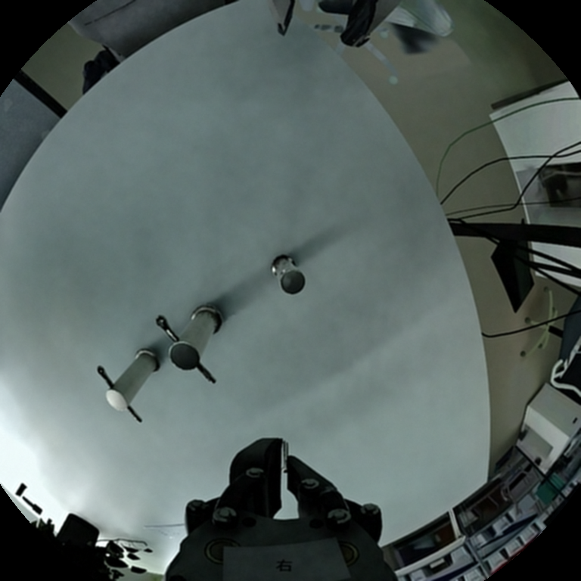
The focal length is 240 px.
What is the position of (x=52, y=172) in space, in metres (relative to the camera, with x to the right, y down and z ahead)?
(-0.244, -0.121, 0.137)

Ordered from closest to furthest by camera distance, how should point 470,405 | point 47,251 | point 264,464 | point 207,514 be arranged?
point 207,514, point 264,464, point 47,251, point 470,405

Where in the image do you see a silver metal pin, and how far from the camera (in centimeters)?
[150, 362], 18.2 centimeters

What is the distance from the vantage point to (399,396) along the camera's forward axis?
234 millimetres

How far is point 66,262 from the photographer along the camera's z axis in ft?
0.531

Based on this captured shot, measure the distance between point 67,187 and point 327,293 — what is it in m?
0.271

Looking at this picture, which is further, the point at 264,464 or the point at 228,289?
the point at 228,289

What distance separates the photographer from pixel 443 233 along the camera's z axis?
0.643 feet

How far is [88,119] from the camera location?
0.132 metres

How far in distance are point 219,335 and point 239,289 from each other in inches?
1.73

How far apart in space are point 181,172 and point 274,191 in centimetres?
7.7

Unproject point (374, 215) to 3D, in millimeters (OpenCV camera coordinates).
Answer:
(70, -62, 186)

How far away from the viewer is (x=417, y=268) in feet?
0.659

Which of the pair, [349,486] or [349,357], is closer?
[349,357]

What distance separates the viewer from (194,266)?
0.180 m

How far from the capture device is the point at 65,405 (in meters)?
0.195

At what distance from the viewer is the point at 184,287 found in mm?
182

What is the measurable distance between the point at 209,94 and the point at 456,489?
0.863 meters
